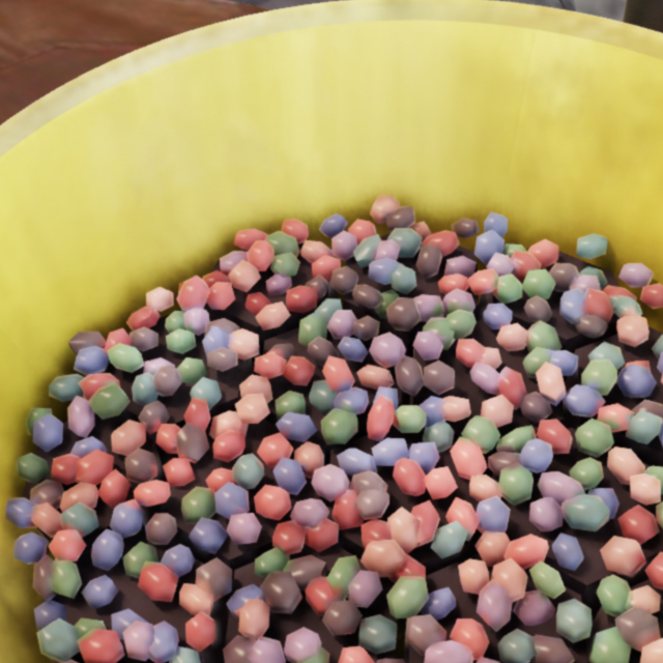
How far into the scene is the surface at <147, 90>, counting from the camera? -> roughly 20.2 centimetres
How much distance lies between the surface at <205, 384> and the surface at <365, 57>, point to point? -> roughly 7.3 centimetres
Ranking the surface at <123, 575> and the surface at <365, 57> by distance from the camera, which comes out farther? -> the surface at <365, 57>
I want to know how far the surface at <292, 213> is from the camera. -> roughly 22.4 centimetres
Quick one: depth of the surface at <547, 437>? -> roughly 18.3 centimetres
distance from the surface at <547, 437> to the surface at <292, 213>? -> roughly 7.4 centimetres
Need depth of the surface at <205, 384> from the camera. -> roughly 19.1 centimetres
